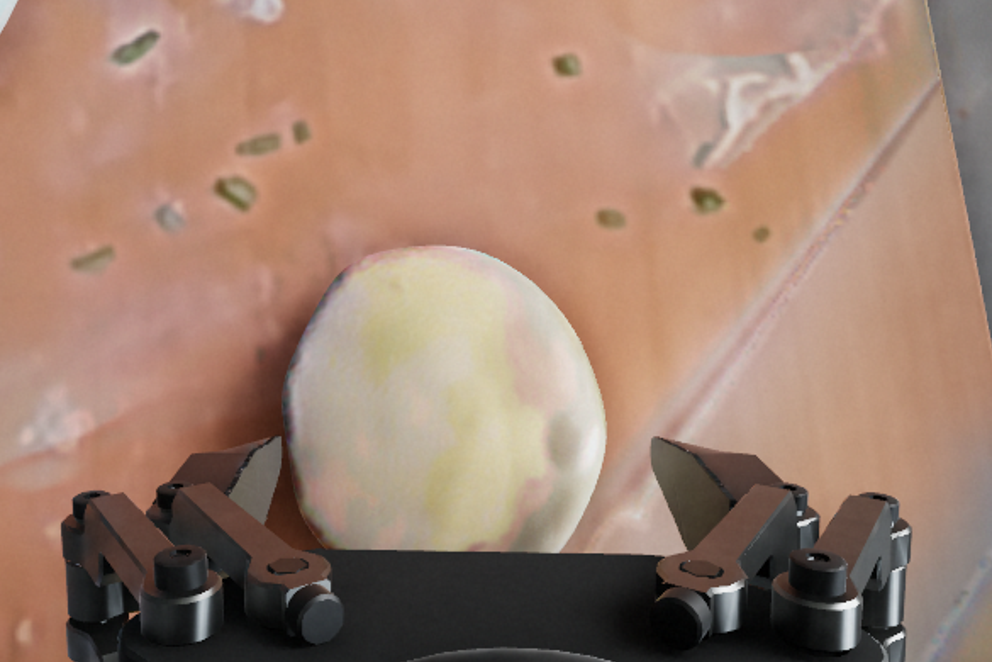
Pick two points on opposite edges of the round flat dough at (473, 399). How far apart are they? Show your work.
Physical size ≈ 8.1 cm
Edges: (281, 396), (601, 401)
Size in pixels = √((601 − 281)² + (401 − 396)²) = 320 px
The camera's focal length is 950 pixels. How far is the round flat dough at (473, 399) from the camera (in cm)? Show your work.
Distance = focal length × physical size ÷ size in pixels = 950 × 8.1 ÷ 320 = 24.0 cm
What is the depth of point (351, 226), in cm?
27.0
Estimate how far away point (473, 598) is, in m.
0.125
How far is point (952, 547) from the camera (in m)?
0.250
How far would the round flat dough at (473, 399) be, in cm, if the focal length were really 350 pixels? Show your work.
Distance = focal length × physical size ÷ size in pixels = 350 × 8.1 ÷ 320 = 8.9 cm
